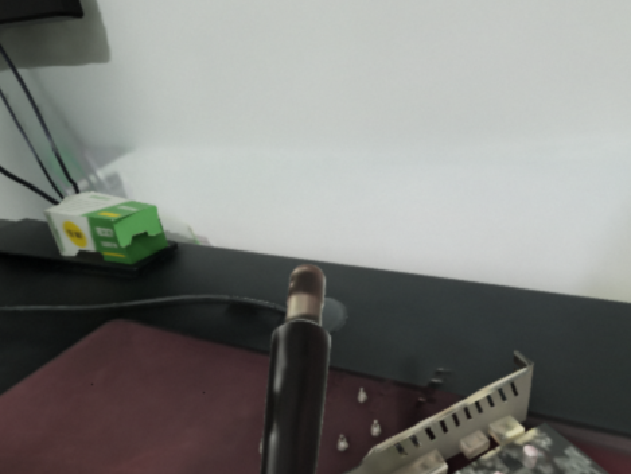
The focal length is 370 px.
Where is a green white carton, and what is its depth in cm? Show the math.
Location: (143, 228)
Edge pixels: (46, 219), (165, 234)
Apparent span = sqrt((165 - 46)^2 + (234 - 219)^2) = 120 px
Real span: about 13.5 cm
Depth = focal length * real span / apparent span = 370 * 13.5 / 120 = 41.6 cm
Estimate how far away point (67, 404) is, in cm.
24.6
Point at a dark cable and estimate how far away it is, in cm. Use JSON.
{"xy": [258, 302], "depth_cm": 32.7}
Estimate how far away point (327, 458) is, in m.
0.204
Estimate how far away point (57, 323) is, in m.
0.334
